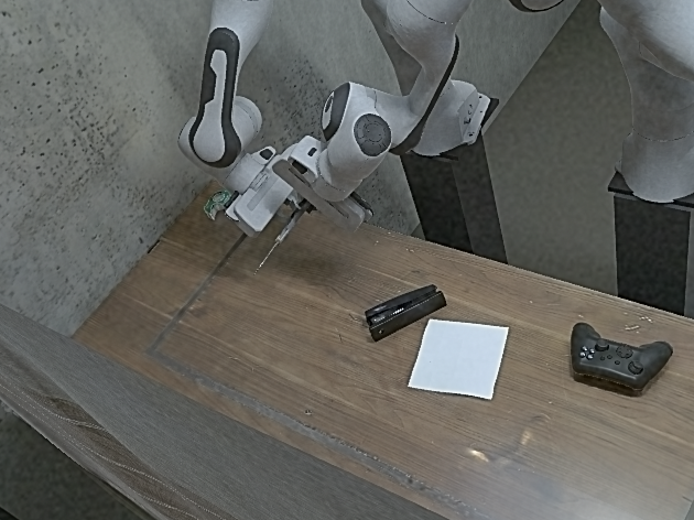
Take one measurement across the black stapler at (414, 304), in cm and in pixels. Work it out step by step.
True size ≈ 15.2 cm
Opposite edges: (369, 327), (441, 291)
Apparent size = √((441 - 369)² + (327 - 291)²) = 80 px
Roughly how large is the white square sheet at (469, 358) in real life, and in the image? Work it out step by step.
True size ≈ 14.7 cm
Opposite edges: (418, 351), (499, 363)
Apparent size = √((499 - 418)² + (363 - 351)²) = 82 px
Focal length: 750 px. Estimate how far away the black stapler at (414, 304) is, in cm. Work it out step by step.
Depth = focal length · true size / apparent size = 750 · 15.2 / 80 = 142.5 cm
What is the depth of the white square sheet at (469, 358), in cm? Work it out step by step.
Depth = focal length · true size / apparent size = 750 · 14.7 / 82 = 134.5 cm
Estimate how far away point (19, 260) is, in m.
1.565
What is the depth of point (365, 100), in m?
1.266
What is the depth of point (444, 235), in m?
1.910
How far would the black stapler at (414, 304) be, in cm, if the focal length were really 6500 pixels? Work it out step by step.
Depth = focal length · true size / apparent size = 6500 · 15.2 / 80 = 1235.0 cm
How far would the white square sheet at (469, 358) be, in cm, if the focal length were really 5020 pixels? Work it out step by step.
Depth = focal length · true size / apparent size = 5020 · 14.7 / 82 = 899.9 cm
